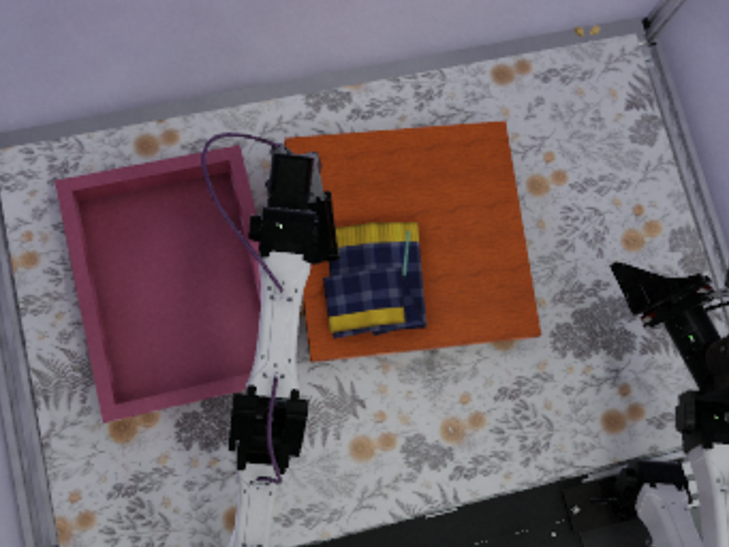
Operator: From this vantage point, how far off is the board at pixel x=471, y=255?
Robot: around 157 centimeters
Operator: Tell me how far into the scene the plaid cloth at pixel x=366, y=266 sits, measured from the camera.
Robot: around 152 centimeters
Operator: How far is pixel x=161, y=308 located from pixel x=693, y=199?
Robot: around 92 centimeters
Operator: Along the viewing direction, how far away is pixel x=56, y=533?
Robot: around 149 centimeters
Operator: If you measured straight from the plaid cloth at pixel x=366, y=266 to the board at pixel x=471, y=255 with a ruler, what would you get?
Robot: around 17 centimeters
